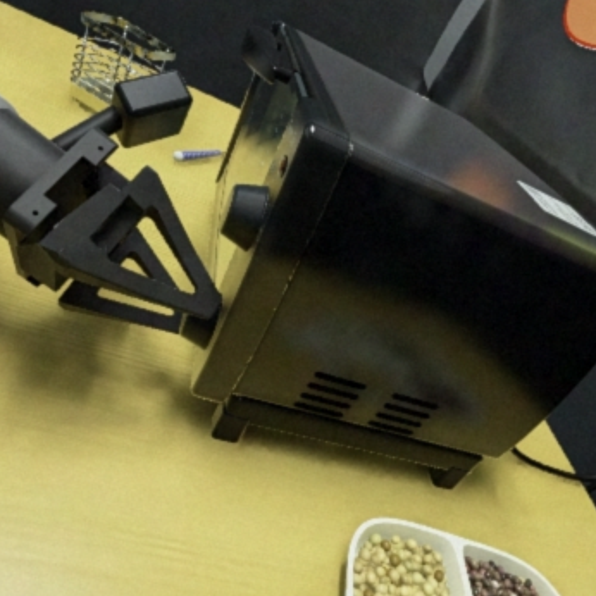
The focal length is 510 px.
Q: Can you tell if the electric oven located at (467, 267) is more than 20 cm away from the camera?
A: Yep
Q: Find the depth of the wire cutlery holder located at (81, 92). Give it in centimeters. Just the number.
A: 66.1
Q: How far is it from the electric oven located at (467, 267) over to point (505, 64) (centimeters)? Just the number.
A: 81.8
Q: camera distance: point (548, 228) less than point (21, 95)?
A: Yep
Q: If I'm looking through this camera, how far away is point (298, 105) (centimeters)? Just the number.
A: 26.6
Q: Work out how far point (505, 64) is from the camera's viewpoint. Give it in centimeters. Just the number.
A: 93.4
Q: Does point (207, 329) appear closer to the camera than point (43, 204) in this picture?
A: Nope
